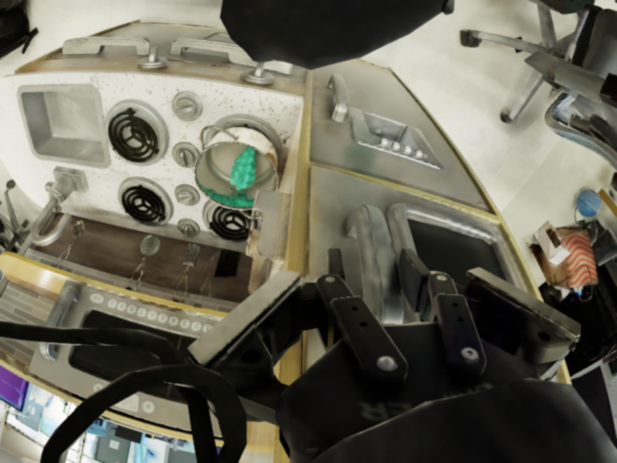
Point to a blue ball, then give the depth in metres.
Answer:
(590,198), 1.028 metres

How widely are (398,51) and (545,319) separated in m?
0.973

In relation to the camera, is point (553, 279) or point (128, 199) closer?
point (128, 199)

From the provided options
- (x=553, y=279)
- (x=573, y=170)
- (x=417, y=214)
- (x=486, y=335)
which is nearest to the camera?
(x=486, y=335)

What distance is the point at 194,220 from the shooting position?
1.930 feet

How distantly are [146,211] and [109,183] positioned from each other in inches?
4.20

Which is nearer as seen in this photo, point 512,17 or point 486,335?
point 486,335

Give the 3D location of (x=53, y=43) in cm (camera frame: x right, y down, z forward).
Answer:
(-103.5, -76.1, 66.4)

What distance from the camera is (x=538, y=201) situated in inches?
47.76

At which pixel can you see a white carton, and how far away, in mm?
(550, 233), 1273 mm

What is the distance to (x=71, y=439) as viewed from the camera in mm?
25

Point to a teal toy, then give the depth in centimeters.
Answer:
(243, 170), 43.1 centimeters

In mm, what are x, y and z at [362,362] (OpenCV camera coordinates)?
(15, 35, 72)

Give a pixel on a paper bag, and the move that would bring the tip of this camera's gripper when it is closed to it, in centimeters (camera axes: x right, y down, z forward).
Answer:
[578,241], offset (163.2, 4.4, 107.0)

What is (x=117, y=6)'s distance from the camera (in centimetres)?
62.9

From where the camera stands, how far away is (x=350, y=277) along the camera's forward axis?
0.629 ft

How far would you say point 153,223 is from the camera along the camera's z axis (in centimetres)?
58.4

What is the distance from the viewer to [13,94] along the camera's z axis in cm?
32.5

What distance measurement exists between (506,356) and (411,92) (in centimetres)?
71.9

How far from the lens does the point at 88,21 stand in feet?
2.107

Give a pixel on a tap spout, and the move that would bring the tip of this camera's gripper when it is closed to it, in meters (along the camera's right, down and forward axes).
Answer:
[42, 215], offset (-0.566, -0.051, 0.234)

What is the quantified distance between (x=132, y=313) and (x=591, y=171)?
78.26 inches
